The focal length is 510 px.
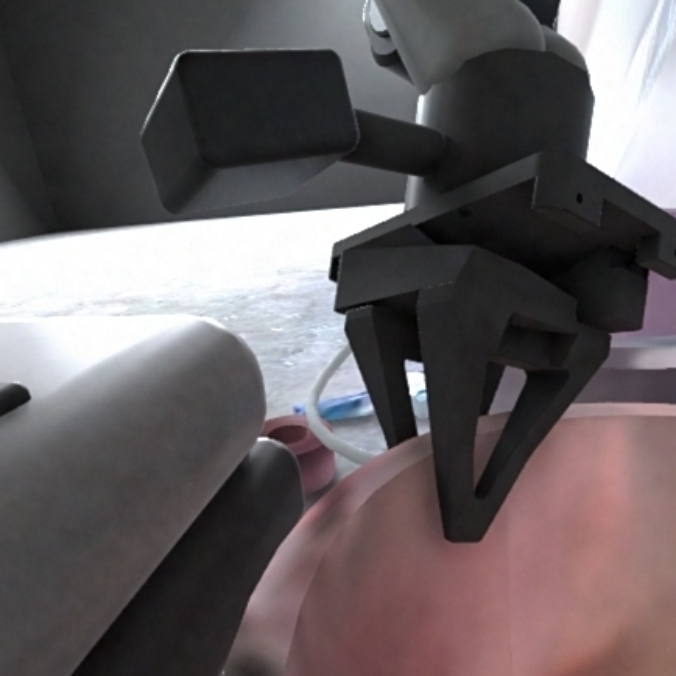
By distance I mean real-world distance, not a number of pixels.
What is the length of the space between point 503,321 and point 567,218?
29mm

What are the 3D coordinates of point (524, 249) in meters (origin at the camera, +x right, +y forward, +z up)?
(0.059, 0.172, 0.026)

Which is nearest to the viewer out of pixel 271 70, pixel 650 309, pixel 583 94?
pixel 271 70

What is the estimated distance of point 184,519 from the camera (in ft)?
0.66

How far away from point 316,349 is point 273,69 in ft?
2.43

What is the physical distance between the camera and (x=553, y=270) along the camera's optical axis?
18.7 cm

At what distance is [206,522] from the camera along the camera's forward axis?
0.779 ft

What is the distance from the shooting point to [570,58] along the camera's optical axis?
18.2 centimetres

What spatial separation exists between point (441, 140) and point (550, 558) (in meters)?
0.15

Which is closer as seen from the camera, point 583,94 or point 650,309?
point 583,94

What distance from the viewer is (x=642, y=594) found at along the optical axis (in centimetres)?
18.9

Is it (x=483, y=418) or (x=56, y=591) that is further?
(x=483, y=418)

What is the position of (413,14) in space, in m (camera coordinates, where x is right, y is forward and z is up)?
(0.024, 0.185, 0.100)

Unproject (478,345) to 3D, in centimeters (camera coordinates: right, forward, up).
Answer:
(3.8, 14.2, -0.4)

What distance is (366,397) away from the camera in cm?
59.9

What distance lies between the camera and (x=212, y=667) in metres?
0.20

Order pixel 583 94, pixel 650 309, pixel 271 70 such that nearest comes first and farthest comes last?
pixel 271 70
pixel 583 94
pixel 650 309

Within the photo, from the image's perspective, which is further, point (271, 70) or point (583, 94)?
point (583, 94)

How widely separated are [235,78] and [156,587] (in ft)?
0.60

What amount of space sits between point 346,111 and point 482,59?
0.06 metres

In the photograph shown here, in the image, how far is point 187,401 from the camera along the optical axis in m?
0.21

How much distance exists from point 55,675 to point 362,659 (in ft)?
0.29

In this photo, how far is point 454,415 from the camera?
0.480ft
